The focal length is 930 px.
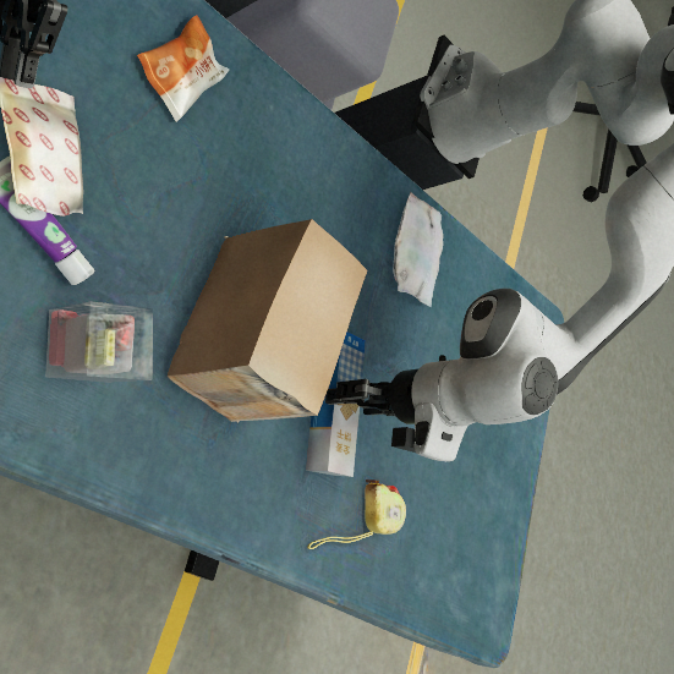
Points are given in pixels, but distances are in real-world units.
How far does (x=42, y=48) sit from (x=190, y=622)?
1429 millimetres

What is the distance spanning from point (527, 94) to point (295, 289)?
0.605m

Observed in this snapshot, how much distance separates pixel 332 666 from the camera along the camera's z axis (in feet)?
7.776

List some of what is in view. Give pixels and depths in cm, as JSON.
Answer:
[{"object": "clear plastic box", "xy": [120, 340], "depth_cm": 105.9}, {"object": "yellow tape measure", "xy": [387, 507], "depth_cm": 142.9}, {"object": "cardboard box", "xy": [279, 317], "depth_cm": 114.7}, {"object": "orange snack bag", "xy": [186, 69], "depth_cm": 125.4}]

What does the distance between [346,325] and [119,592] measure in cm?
103.5

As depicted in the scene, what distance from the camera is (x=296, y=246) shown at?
1.189 meters

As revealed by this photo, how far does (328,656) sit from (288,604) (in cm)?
19.5

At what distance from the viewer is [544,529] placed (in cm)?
308.9

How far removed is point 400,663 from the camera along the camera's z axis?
8.351 ft

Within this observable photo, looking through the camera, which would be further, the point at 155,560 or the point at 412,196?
the point at 155,560

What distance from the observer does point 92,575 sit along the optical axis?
193.1cm

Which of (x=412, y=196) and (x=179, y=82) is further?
(x=412, y=196)

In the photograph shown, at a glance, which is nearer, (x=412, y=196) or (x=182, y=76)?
(x=182, y=76)

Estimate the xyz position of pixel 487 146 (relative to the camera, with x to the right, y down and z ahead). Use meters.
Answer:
(0.264, -0.335, 1.645)

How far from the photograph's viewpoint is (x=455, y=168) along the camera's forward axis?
5.600 ft

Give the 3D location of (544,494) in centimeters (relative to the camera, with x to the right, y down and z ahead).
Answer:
(68.9, 52.3, 311.0)

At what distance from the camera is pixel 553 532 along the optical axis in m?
3.121

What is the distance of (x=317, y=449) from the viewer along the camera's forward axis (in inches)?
53.57
